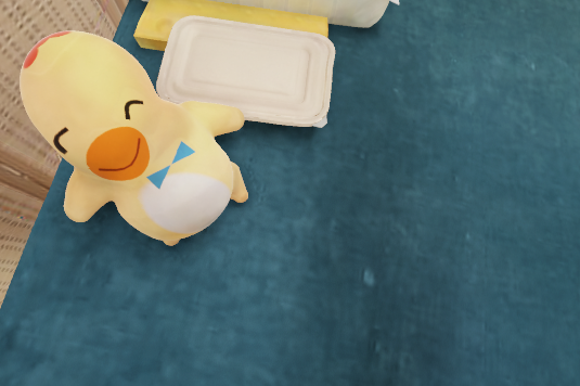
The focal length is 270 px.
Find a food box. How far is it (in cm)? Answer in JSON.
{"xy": [218, 53], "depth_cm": 31.5}
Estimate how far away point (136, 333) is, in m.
0.27
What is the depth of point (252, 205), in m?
0.30
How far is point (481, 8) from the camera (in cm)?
38.9
